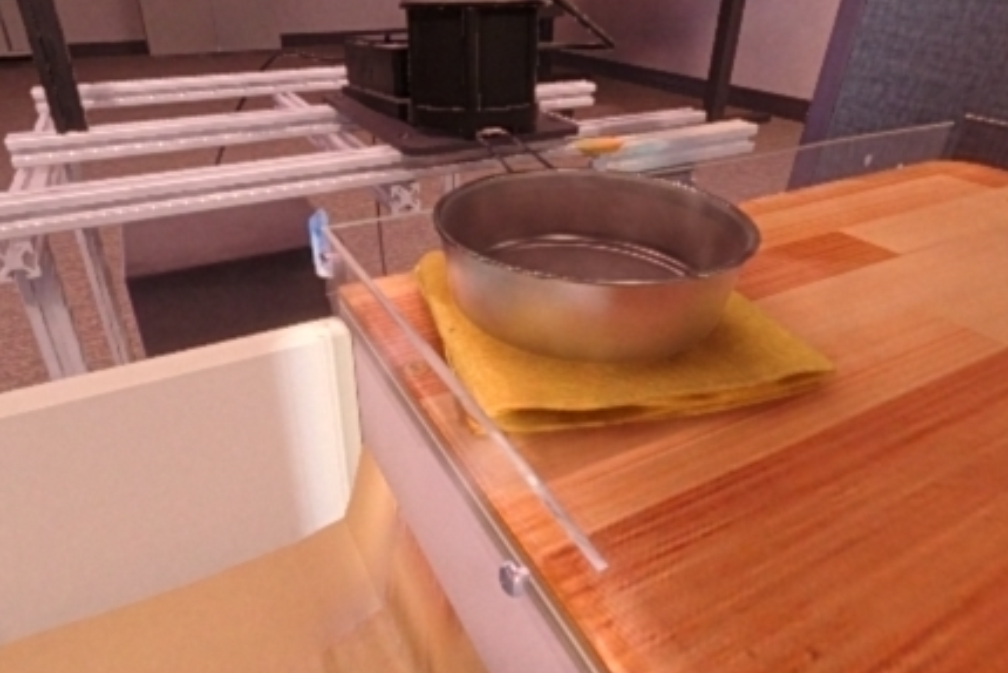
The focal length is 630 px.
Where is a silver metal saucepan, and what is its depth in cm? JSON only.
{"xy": [620, 273], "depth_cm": 22.2}
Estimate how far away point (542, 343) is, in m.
0.171
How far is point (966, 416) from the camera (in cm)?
16.9
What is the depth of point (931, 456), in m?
0.155
